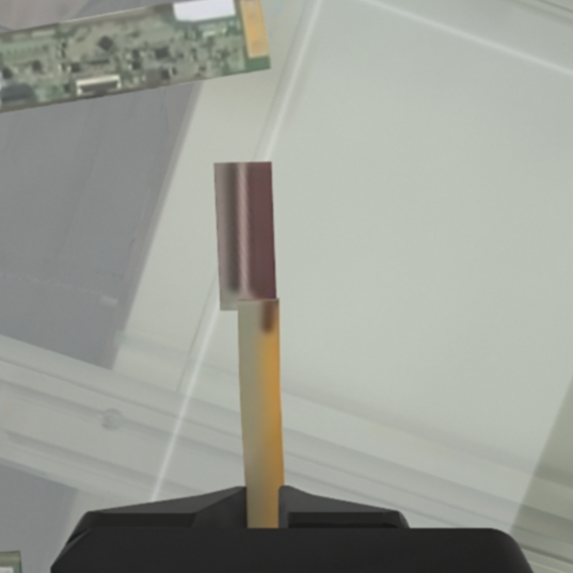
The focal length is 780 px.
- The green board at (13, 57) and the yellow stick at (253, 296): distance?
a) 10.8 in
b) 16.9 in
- a) 10.8 in
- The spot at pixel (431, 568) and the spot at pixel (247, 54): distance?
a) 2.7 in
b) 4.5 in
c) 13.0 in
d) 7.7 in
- c) 13.0 in
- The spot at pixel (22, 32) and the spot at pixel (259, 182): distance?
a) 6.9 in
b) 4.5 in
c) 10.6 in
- c) 10.6 in
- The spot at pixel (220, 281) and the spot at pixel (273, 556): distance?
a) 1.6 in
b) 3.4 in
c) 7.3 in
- b) 3.4 in
